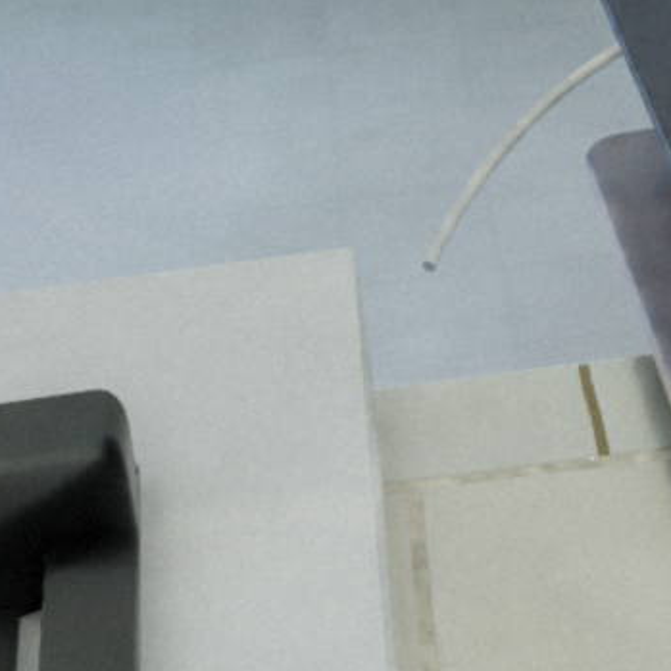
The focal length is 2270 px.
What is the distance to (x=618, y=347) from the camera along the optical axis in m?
2.08

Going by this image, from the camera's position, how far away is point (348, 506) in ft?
1.69

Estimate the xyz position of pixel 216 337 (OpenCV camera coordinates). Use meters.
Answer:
(-0.030, 0.000, 0.571)

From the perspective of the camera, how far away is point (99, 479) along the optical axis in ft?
1.62

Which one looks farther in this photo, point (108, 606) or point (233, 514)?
point (233, 514)

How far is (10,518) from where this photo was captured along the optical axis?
0.49 metres

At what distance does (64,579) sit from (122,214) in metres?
1.89

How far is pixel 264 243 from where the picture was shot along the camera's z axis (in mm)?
2290

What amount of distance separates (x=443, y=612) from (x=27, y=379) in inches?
4.69

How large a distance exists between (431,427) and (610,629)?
87 millimetres

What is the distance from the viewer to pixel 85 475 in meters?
0.49

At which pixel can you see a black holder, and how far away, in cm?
[14, 541], 49.1 cm

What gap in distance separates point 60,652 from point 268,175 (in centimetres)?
193.4

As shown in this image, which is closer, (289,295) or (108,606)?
(108,606)

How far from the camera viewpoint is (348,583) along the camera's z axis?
0.49 m

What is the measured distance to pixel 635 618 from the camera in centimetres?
52.8

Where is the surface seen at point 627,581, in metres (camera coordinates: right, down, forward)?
(0.069, 0.058, 0.538)
